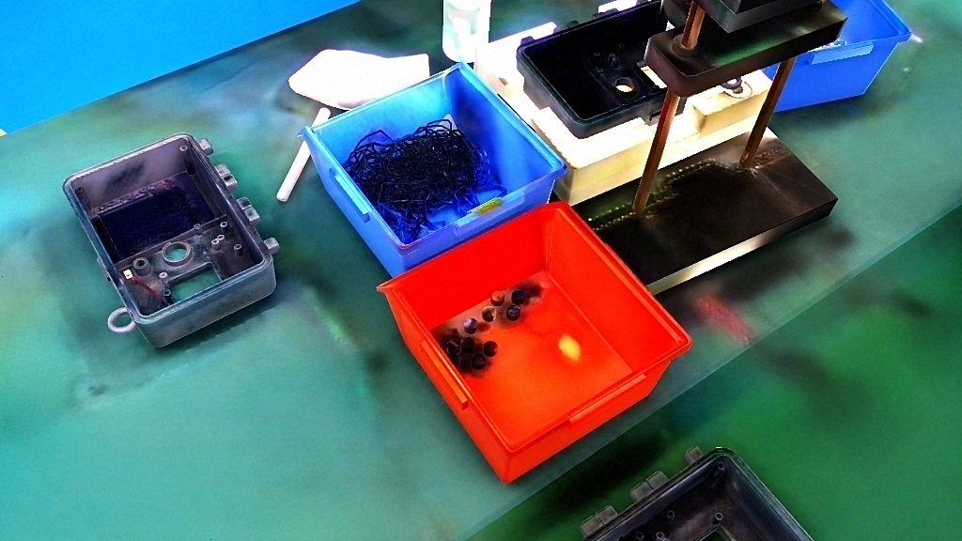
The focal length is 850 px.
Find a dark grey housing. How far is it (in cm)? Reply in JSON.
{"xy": [145, 201], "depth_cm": 59.7}
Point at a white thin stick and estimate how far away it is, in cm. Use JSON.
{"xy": [302, 152], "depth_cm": 62.5}
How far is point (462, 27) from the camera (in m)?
0.67
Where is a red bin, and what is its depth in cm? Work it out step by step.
Location: (587, 322)
Edge pixels: (437, 388), (629, 267)
Size in the image = sqrt((629 - 437)^2 + (388 - 267)^2) = 227 px
True size: about 13.4 cm
Depth = focal length * true size / size in the image = 850 * 13.4 / 227 = 50.2 cm
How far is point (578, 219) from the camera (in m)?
0.52
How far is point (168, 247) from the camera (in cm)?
57.1
